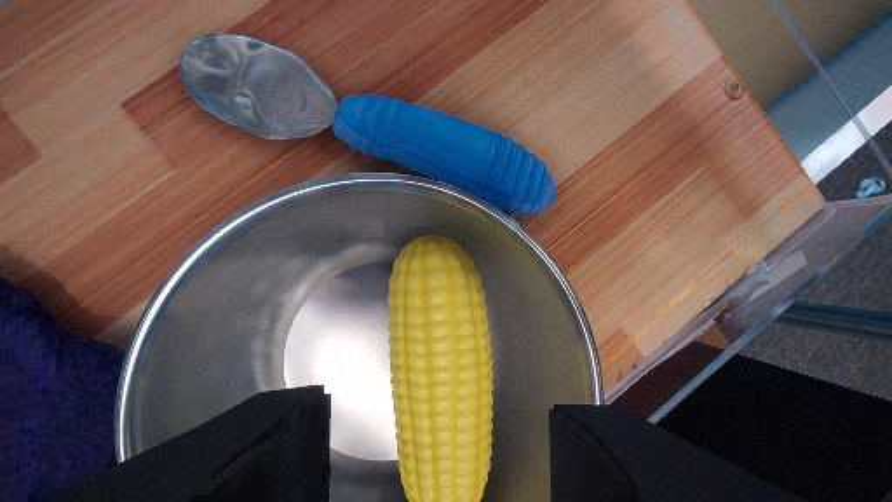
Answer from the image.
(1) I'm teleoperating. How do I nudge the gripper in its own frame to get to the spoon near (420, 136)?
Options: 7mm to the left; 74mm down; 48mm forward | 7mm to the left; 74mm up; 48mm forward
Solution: 7mm to the left; 74mm up; 48mm forward
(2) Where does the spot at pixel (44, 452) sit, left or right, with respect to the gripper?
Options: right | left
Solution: left
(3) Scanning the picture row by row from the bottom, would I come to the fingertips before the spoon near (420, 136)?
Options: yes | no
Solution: yes
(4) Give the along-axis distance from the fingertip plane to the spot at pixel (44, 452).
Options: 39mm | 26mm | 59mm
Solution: 39mm
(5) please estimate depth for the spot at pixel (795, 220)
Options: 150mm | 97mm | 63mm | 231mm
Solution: 150mm
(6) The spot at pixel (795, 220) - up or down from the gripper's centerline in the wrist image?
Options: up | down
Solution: up
